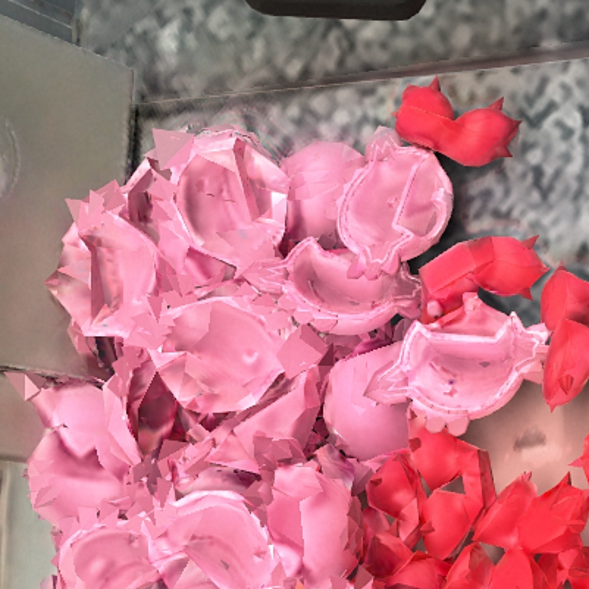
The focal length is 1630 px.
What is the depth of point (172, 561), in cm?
34.3
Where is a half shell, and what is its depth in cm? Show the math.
Pixel: (403, 190)
Endpoints: (346, 277), (428, 150)
Apparent size = sqrt((428 - 346)**2 + (277 - 150)**2) = 151 px
Physical size ~ 3.5 cm
Depth = focal length * physical size / apparent size = 1630 * 3.5 / 151 = 37.8 cm
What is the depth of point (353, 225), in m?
0.38
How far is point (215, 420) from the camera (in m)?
0.37
